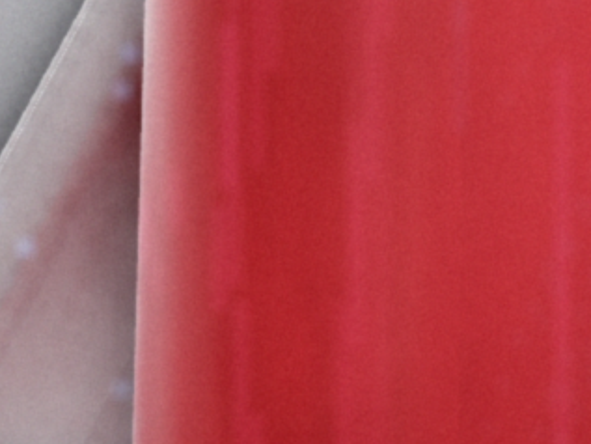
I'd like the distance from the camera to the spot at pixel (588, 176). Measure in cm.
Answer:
around 9.1 centimeters
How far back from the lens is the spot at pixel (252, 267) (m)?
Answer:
around 0.096 meters
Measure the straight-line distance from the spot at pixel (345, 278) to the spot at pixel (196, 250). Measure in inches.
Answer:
around 0.4 inches
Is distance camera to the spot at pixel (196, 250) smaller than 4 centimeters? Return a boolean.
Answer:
false
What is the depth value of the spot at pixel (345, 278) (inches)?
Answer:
around 3.6 inches
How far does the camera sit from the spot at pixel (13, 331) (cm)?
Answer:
around 12.9 centimeters
